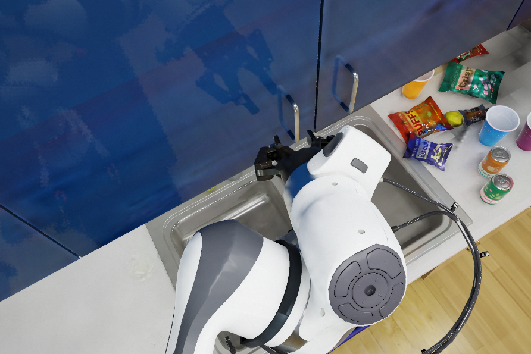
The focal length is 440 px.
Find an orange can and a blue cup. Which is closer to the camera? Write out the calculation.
Orange can: pixel (497, 161), depth ≈ 124.5 cm
Blue cup: pixel (496, 123), depth ≈ 137.1 cm
Comparison: 124.5 < 137.1
Answer: orange can
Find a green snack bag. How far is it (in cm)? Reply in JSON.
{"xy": [469, 86], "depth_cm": 144.3}
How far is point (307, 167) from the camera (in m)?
0.491
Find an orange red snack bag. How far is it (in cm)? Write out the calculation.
Position in the image: (410, 122)
Opposite edges: (399, 131), (441, 112)
Apparent size = √((441 − 399)² + (131 − 112)²) = 46 px
True size ≈ 14.5 cm
Depth = focal length × true size / apparent size = 440 × 14.5 / 46 = 138.7 cm
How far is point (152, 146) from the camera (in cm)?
59.3
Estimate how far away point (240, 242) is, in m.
0.404
